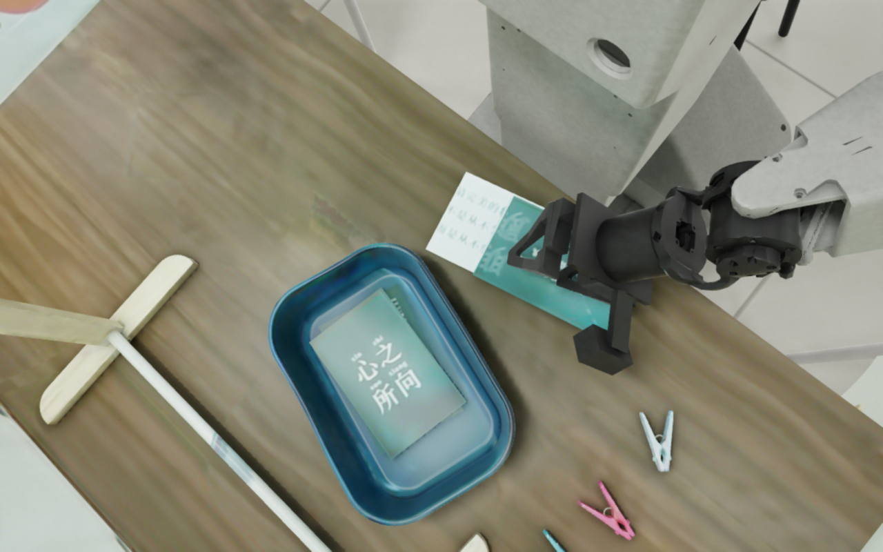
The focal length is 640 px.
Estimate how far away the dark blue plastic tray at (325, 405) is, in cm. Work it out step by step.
Actual span ≈ 24.6 cm
Edges: (324, 269), (456, 498)
Span in pixels = sqrt((456 - 324)^2 + (498 - 269)^2) = 264 px
Distance from the camera = focal length * actual span / span in pixels = 640 * 24.6 / 264 = 59.6 cm
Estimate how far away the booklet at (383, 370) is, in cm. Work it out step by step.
Actual span ≈ 14.6 cm
Edges: (343, 316), (428, 430)
Span in pixels = sqrt((428 - 343)^2 + (430 - 316)^2) = 142 px
Distance from the camera = focal length * actual span / span in pixels = 640 * 14.6 / 142 = 65.8 cm
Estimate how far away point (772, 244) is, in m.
0.421
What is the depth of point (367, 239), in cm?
67.9
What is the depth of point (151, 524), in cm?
65.2
